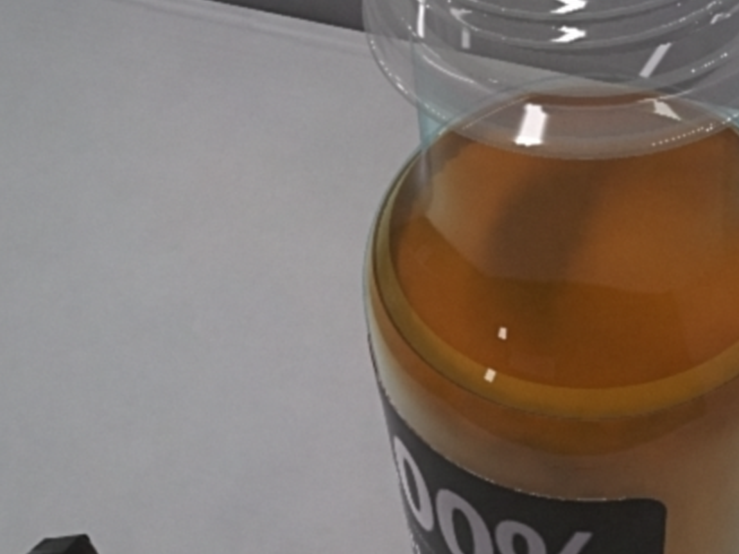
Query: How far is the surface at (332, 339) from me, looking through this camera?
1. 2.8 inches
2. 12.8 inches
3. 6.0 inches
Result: 2
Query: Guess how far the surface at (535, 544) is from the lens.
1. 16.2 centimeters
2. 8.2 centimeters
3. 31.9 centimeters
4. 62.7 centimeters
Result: 1
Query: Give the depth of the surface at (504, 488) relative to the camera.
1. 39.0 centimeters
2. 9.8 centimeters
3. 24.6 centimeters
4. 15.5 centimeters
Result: 4
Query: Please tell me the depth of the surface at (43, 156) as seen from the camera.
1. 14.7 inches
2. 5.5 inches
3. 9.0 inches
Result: 1
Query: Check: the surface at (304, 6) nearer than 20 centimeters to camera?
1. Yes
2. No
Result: 2
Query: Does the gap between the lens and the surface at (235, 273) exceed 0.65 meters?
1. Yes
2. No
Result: 2
